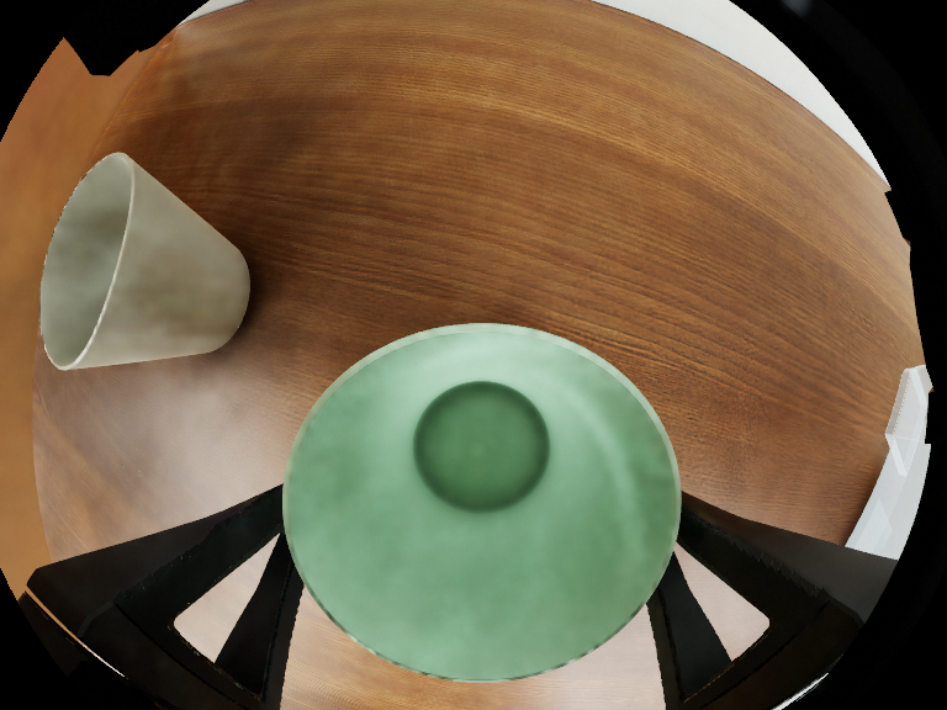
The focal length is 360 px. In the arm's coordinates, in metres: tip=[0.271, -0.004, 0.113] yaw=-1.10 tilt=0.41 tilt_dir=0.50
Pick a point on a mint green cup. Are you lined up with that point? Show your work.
Mint green cup: pixel (511, 525)
Where the gripper would land: (475, 463)
Offset right in the image: about 0.013 m
Offset up in the image: about -0.020 m
Image right, in the arm's axes = (cos(yaw), sin(yaw)) = (cos(-1.10), sin(-1.10)) = (0.454, -0.891)
Image up, in the arm's axes = (-sin(yaw), cos(yaw)) = (0.891, 0.454)
Move = offset right * image right + offset up * image up = 0.013 * (0.454, -0.891) + (-0.020) * (0.891, 0.454) = (-0.012, -0.021) m
Goal = tip + move = (0.271, -0.004) + (-0.012, -0.021) = (0.259, -0.025) m
Distance to move = sqrt((-0.012)^2 + (-0.021)^2) = 0.024 m
Lined up (within 0.02 m)? 0.024 >= 0.02, so no
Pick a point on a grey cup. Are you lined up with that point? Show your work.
Grey cup: pixel (110, 233)
Where the gripper would land: (475, 463)
Offset right in the image: about -0.159 m
Offset up in the image: about 0.093 m
Image right, in the arm's axes = (cos(yaw), sin(yaw)) = (cos(-1.10), sin(-1.10)) = (0.454, -0.891)
Image up, in the arm's axes = (-sin(yaw), cos(yaw)) = (0.891, 0.454)
Move = offset right * image right + offset up * image up = -0.159 * (0.454, -0.891) + 0.093 * (0.891, 0.454) = (0.011, 0.184) m
Goal = tip + move = (0.271, -0.004) + (0.011, 0.184) = (0.282, 0.180) m
Distance to move = sqrt(0.011^2 + 0.184^2) = 0.184 m
Lined up (within 0.02 m)? 0.184 >= 0.02, so no
